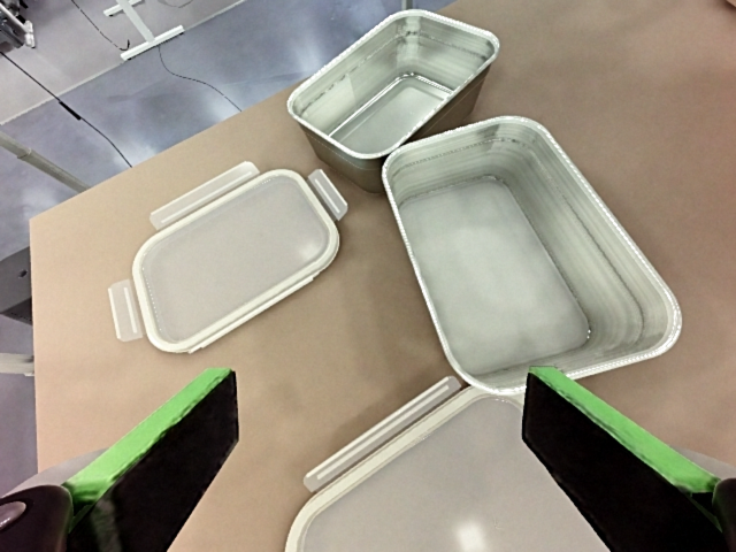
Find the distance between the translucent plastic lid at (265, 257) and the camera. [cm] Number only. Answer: 24.3
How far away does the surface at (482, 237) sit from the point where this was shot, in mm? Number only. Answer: 231
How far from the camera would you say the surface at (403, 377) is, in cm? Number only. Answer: 19.9
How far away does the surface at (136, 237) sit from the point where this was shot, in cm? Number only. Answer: 28.5
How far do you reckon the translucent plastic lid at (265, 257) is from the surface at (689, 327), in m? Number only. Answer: 0.336
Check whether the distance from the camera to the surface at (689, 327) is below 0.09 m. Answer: No
